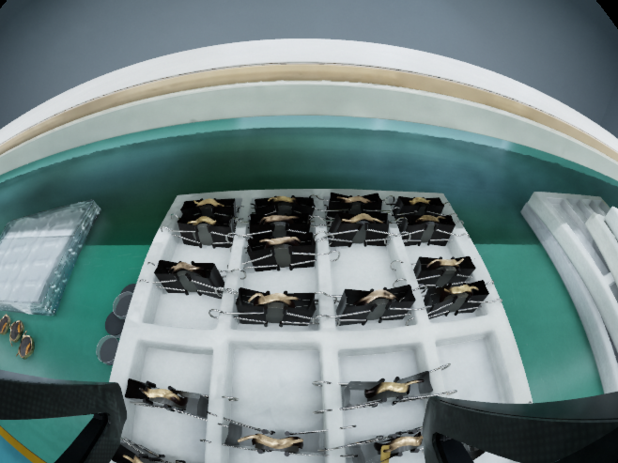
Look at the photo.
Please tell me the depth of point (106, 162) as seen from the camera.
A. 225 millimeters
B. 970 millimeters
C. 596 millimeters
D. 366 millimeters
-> C
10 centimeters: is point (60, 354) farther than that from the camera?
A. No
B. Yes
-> B
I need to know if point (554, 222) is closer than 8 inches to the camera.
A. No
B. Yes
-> A
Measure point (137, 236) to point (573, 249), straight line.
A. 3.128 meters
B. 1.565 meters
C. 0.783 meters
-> C
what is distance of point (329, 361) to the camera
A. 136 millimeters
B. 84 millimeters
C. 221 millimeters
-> C
